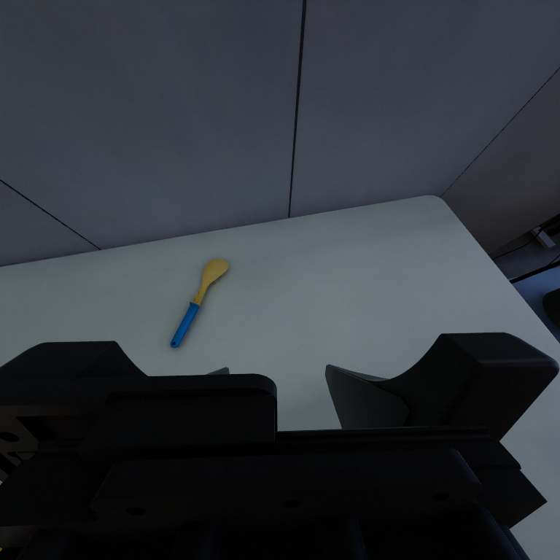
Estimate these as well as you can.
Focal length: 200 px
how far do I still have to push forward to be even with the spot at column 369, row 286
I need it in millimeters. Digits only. 219
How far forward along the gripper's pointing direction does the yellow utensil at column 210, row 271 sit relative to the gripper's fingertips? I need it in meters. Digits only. 0.234
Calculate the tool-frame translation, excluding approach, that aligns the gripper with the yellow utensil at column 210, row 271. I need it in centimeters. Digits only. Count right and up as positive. -12.1, -1.4
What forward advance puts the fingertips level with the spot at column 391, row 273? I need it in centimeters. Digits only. 24.0
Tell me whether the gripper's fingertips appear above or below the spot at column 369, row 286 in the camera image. below
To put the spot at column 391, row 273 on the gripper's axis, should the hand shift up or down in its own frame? down
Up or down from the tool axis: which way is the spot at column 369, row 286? down
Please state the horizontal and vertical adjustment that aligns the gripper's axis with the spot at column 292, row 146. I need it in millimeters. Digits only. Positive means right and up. +29, +186
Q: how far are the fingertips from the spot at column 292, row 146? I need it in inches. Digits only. 12.5
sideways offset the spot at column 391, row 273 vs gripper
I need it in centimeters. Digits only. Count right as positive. +22.9
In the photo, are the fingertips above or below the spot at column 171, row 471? above
